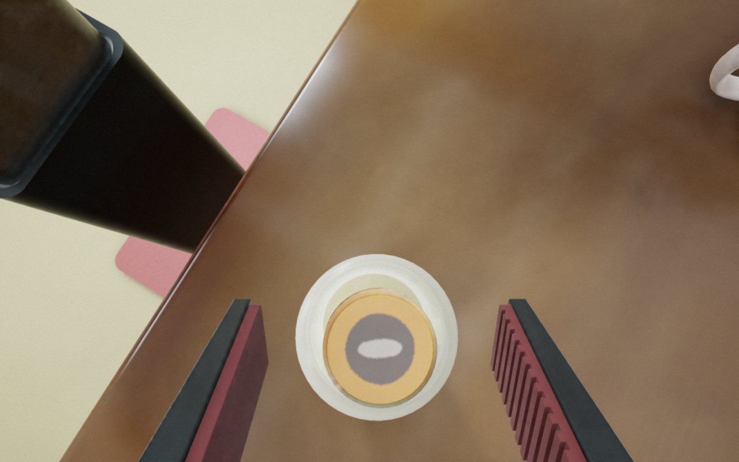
How far are the tips of the gripper jaws from the point at (442, 132)?
A: 0.065 meters B: 0.129 meters C: 0.033 meters D: 0.257 meters
Answer: D
Give the vertical distance between the gripper's pointing direction and the point at (27, 26) in the hand-mounted camera view.
A: 0.074 meters up B: 0.074 meters down
Answer: A
How much left-right adjustment before the fingers are lined up with the point at (312, 94)?
A: 0.049 meters right B: 0.049 meters left
Answer: B
Still short of the point at (27, 26) after the jaws advance 0.12 meters straight ahead?
A: No B: Yes
Answer: B
Before grasping the point at (27, 26), should you move the gripper right?
A: No B: Yes
Answer: A
